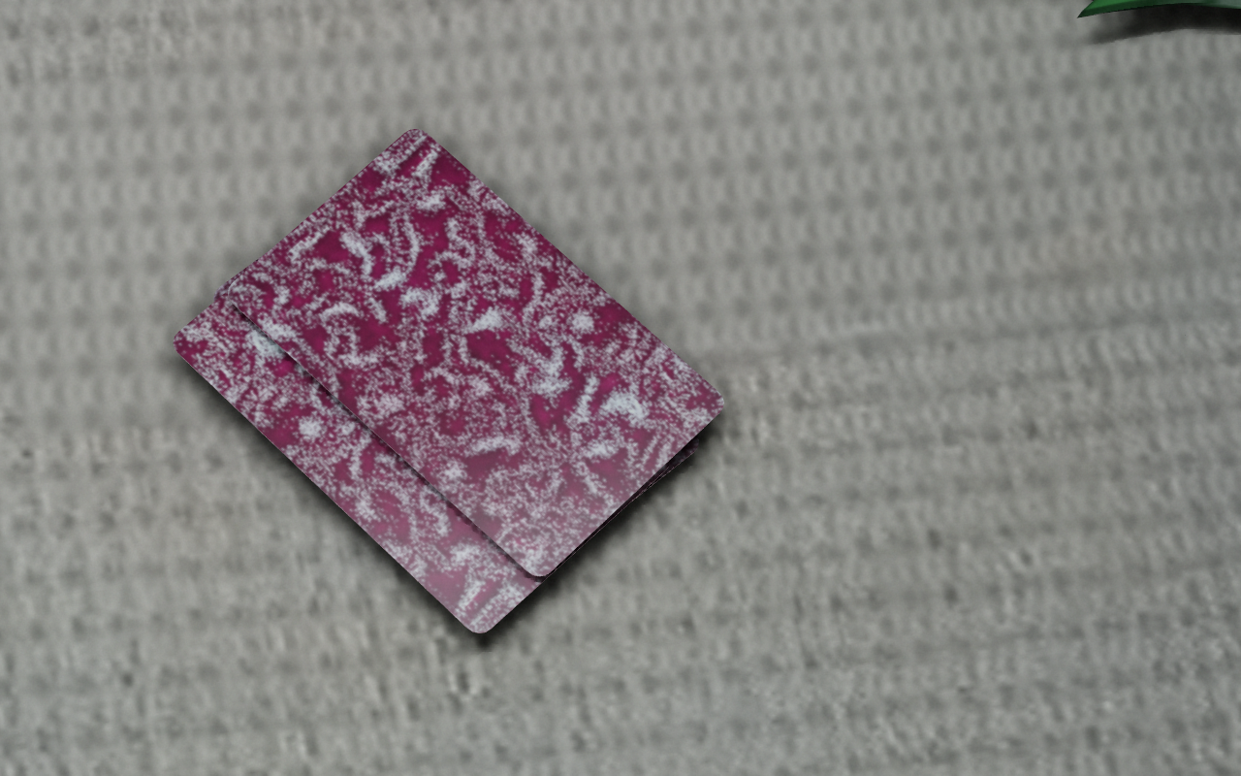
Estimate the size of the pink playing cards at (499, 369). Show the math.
Physical span ≈ 8.6 cm
Edge pixels: (320, 206), (634, 492)
Span in the image = √((634 - 320)² + (492 - 206)²) = 425 px
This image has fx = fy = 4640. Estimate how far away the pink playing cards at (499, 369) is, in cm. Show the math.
Distance from the camera = focal length × physical span / span in the image = 4640 × 8.6 / 425 = 93.9 cm
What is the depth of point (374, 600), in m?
0.897
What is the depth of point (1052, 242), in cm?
95.1
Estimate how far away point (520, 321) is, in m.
0.918
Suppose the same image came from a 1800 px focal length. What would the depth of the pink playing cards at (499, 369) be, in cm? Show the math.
Distance from the camera = focal length × physical span / span in the image = 1800 × 8.6 / 425 = 36.4 cm
